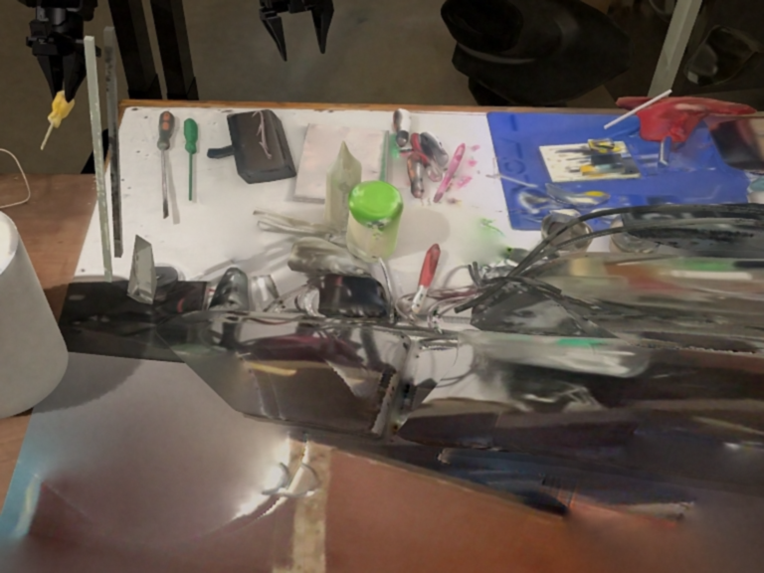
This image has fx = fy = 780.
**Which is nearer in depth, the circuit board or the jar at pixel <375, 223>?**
The jar

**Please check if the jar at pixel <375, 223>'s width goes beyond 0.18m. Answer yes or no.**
No

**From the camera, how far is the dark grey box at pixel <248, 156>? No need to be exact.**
About 1.3m

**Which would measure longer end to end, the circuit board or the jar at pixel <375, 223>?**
The circuit board

